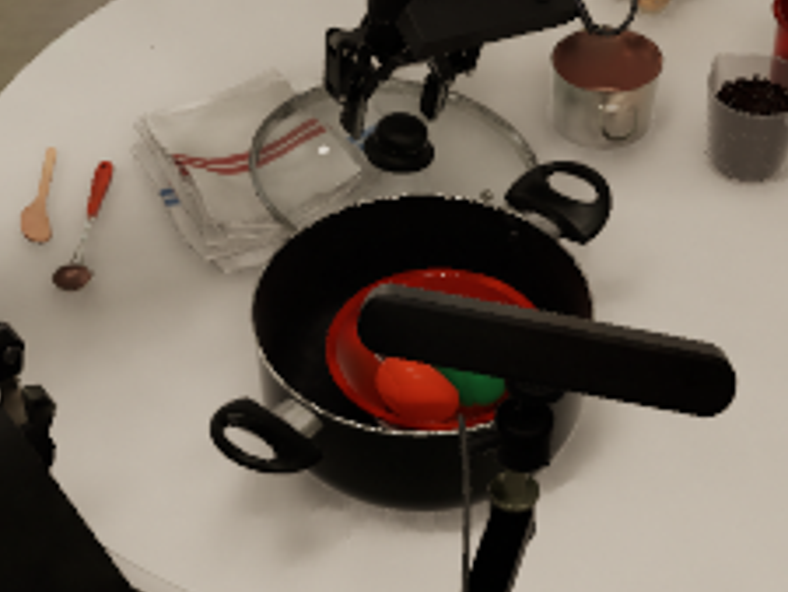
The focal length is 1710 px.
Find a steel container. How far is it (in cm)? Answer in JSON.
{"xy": [590, 103], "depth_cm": 144.2}
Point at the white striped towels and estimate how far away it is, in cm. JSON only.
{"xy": [211, 155], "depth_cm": 146.9}
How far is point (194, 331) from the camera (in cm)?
137.2
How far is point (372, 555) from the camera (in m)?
1.199
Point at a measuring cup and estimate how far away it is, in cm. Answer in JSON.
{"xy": [744, 141], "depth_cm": 139.0}
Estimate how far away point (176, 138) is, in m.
1.477
